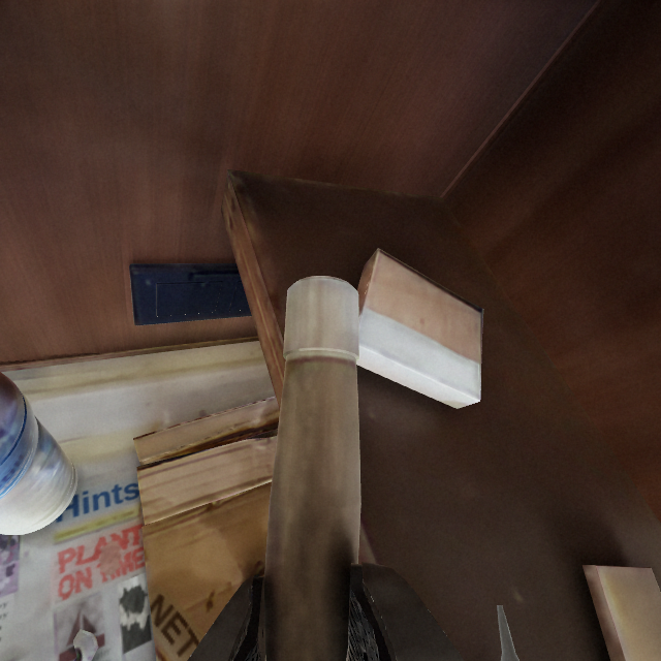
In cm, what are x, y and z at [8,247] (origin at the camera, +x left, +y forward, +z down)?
(19.8, 20.9, -5.1)

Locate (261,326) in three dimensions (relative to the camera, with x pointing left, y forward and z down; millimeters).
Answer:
(39, 192, -2)

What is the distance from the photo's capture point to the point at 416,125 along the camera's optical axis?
23.5 centimetres

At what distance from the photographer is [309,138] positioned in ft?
0.709

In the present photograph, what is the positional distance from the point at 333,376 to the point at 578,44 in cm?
27.5

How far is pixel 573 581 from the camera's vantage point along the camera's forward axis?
0.527 feet

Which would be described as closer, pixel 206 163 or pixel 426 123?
pixel 206 163

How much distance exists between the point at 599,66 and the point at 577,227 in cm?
9.4

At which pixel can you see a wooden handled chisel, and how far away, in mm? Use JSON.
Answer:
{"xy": [332, 479], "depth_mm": 87}

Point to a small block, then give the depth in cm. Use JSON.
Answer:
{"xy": [438, 331], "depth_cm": 17.2}

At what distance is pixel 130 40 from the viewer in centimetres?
14.7

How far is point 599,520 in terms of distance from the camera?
18.7 centimetres

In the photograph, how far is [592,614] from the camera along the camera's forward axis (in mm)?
156

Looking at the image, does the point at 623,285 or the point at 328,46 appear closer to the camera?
the point at 328,46

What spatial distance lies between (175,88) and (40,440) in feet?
0.700

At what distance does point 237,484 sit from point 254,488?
18 millimetres

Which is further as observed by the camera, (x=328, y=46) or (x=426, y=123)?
(x=426, y=123)

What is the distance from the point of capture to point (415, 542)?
0.140 metres

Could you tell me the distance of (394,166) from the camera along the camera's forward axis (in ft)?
0.857
